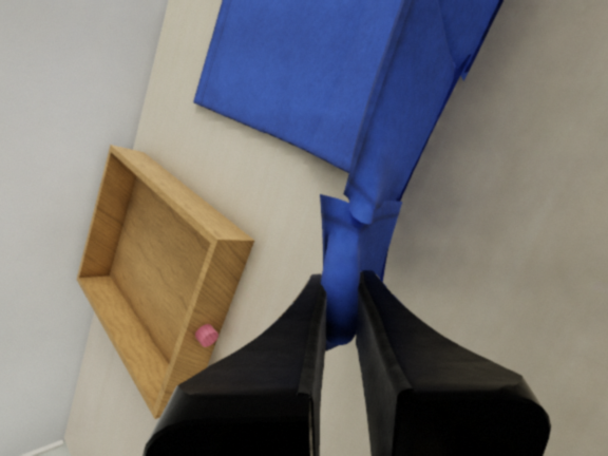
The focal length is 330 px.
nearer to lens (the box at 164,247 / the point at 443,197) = point at 443,197
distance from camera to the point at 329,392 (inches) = 10.6
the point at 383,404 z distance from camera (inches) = 2.5
